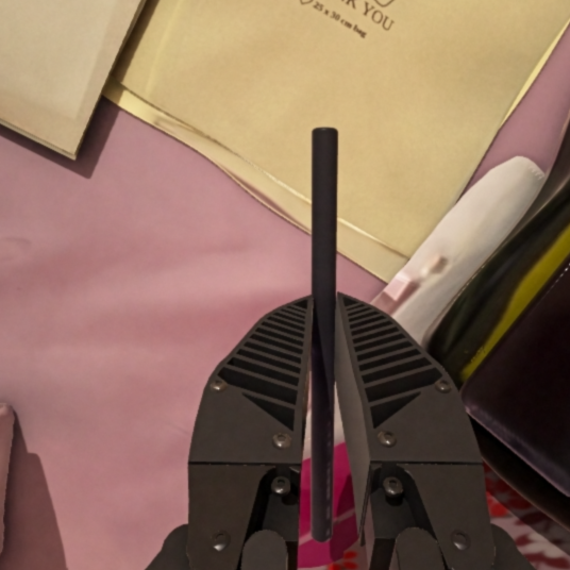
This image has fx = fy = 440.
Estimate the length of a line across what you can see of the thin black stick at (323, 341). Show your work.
True size ≈ 13.9 cm
Edge pixels: (323, 542), (325, 126)
Apparent size = √((325 - 323)² + (542 - 126)²) = 416 px
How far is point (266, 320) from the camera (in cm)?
12.6
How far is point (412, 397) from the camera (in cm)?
10.1
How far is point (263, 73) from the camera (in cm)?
27.9
